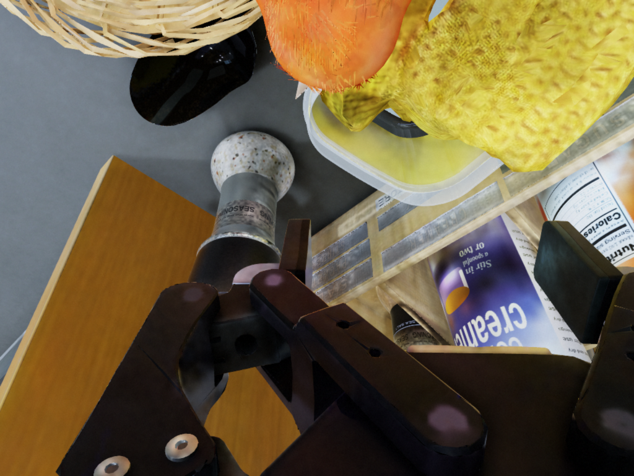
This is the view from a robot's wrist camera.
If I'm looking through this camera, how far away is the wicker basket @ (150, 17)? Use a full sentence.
The wicker basket @ (150, 17) has a depth from the camera of 24.0 centimeters.
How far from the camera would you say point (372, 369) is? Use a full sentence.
From where the picture was taken, point (372, 369) is about 8.5 centimeters away.
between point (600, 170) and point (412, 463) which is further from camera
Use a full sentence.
Checking point (600, 170) against point (412, 463), the farther from the camera turns out to be point (600, 170).
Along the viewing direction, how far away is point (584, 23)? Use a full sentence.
The camera sees point (584, 23) at a depth of 21.0 centimeters.
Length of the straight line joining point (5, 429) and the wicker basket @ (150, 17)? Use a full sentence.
The actual distance between point (5, 429) and the wicker basket @ (150, 17) is close to 20.6 centimeters.
